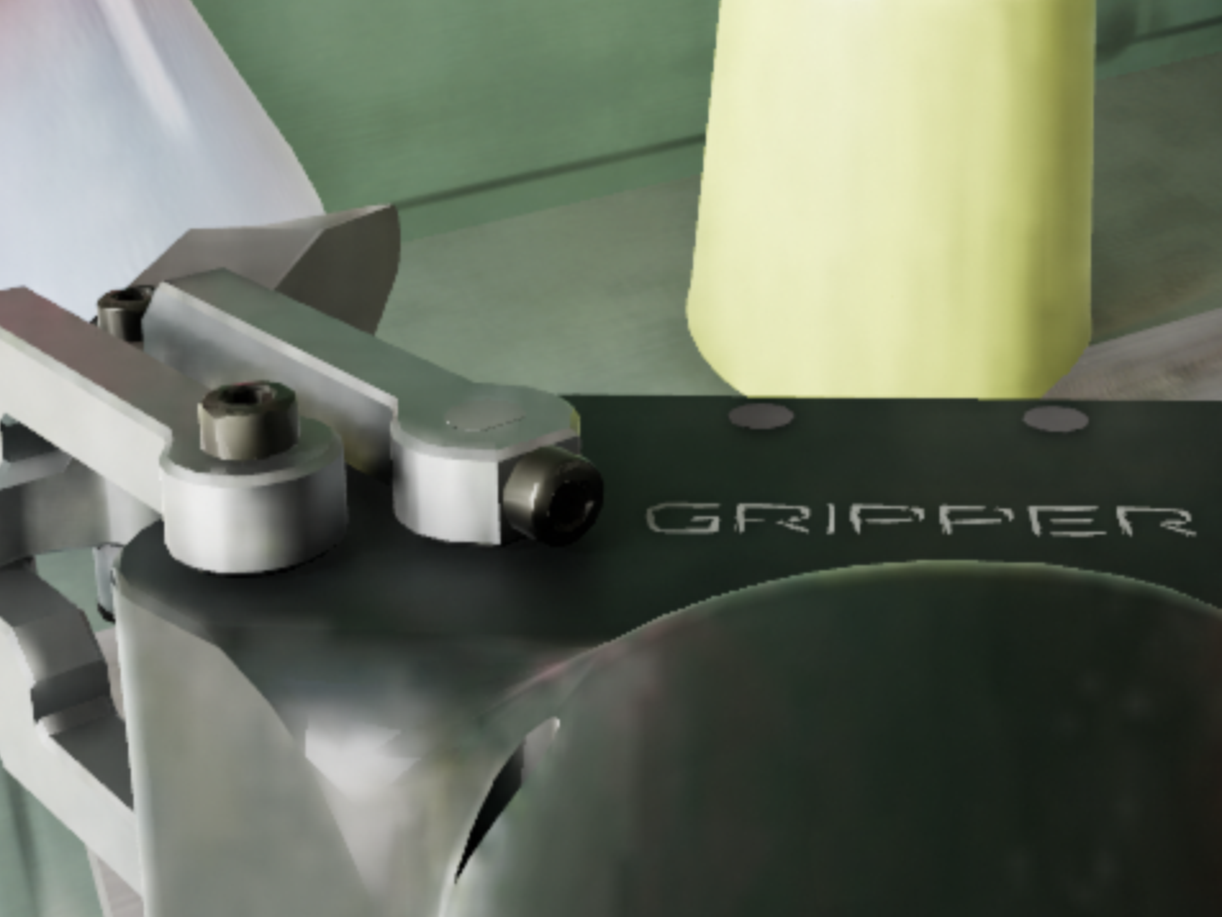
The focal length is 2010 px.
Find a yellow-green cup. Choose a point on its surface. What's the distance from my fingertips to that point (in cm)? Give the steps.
Where the fingertips would meet: at (865, 196), depth ≈ 23.0 cm
Yellow-green cup: at (930, 268), depth ≈ 35.6 cm
Forward = object depth − fingertip depth = 35.6 − 23.0 = 12.6 cm
Right of the fingertips ≈ 1.2 cm
Down from the fingertips ≈ 0.9 cm
Straight-line distance = √(forward² + right² + down²) = √(12.6² + 1.2² + 0.9²) = 12.7 cm
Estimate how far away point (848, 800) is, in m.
0.071
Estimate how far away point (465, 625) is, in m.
0.107
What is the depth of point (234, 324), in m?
0.133
